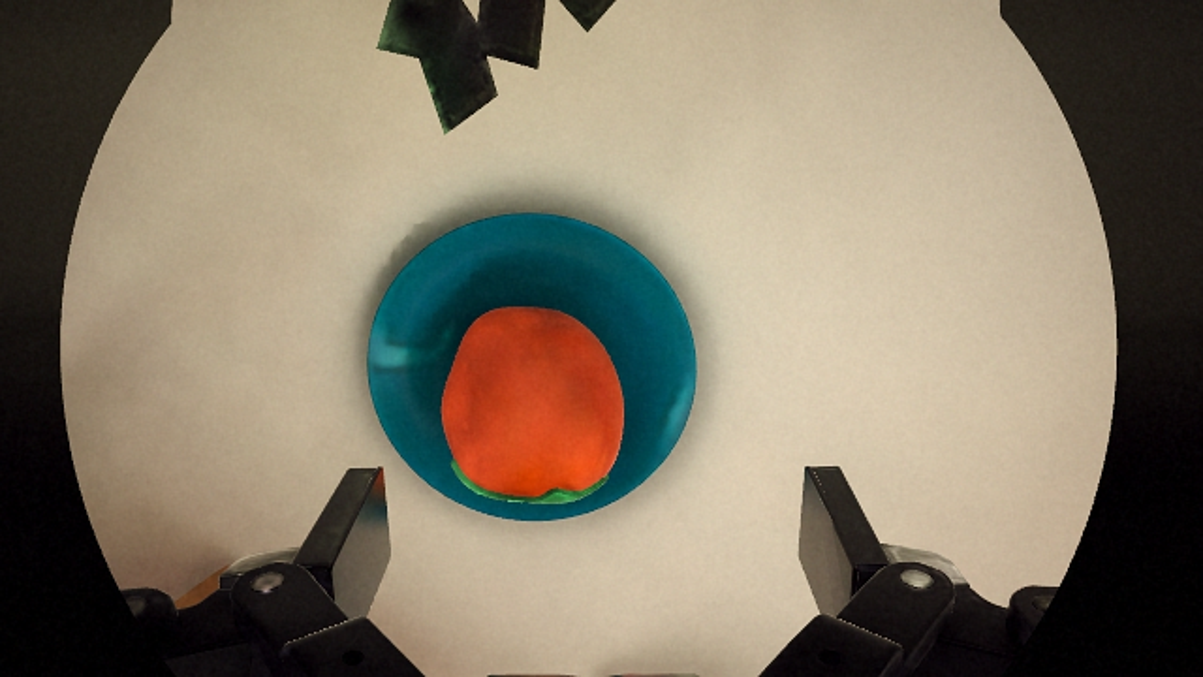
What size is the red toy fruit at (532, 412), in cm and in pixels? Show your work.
Physical size ≈ 5.4 cm
Opposite edges: (532, 307), (532, 503)
Size in the image = 503 − 307 = 196 px
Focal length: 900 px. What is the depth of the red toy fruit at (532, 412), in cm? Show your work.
Depth = focal length × physical size ÷ size in the image = 900 × 5.4 ÷ 196 = 24.8 cm
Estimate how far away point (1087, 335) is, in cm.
28.2
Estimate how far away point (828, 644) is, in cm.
11.7
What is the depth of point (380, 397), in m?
0.27
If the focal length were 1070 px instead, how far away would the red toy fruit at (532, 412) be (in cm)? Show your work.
Depth = focal length × physical size ÷ size in the image = 1070 × 5.4 ÷ 196 = 29.5 cm
